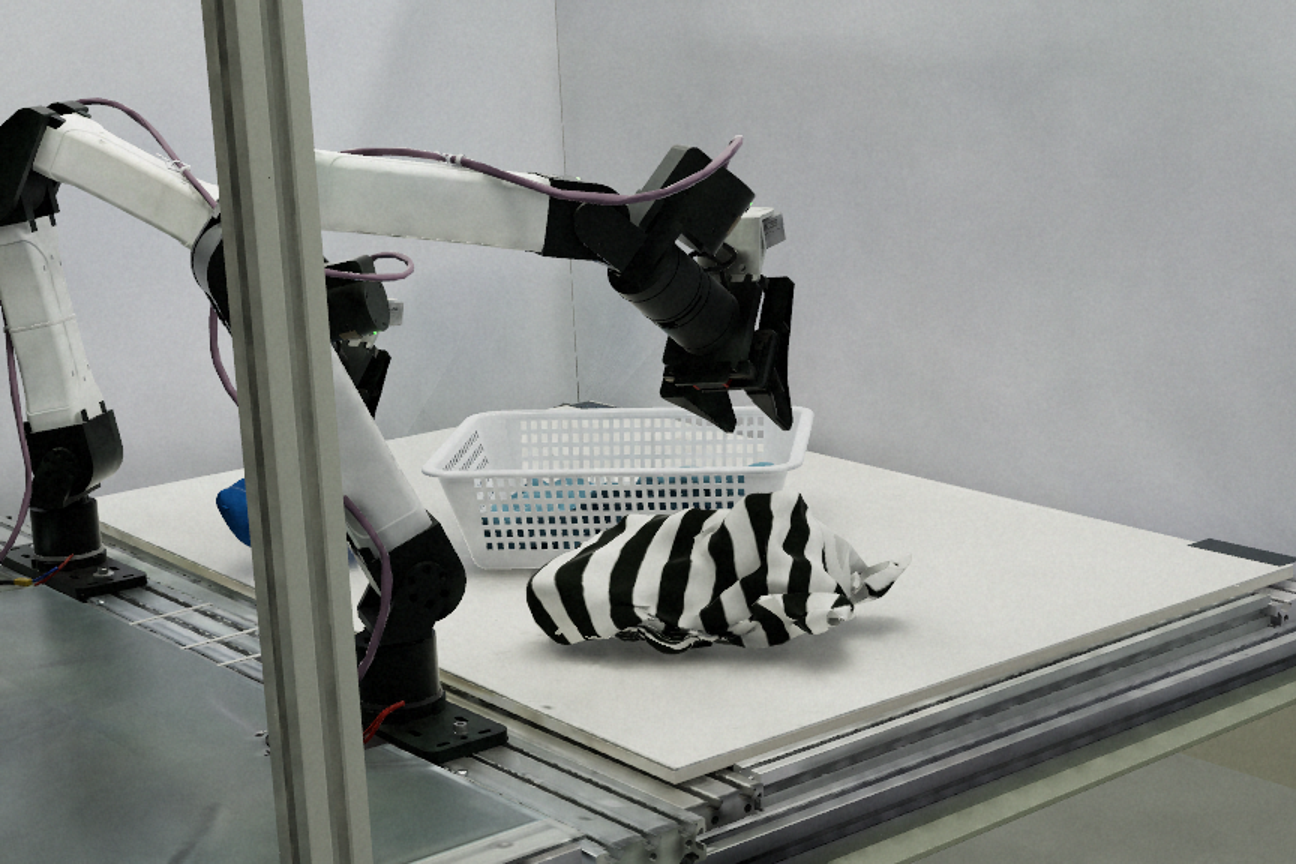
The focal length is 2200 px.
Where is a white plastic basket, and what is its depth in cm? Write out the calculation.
Location: (471, 488)
Edges: (444, 490), (784, 484)
Size in pixels = √((784 - 444)² + (490 - 484)²) = 340 px
Physical size ≈ 31.4 cm
Depth = focal length × physical size / size in pixels = 2200 × 31.4 / 340 = 203.2 cm
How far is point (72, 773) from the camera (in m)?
1.58
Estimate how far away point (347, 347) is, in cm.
211.4
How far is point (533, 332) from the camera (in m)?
2.85
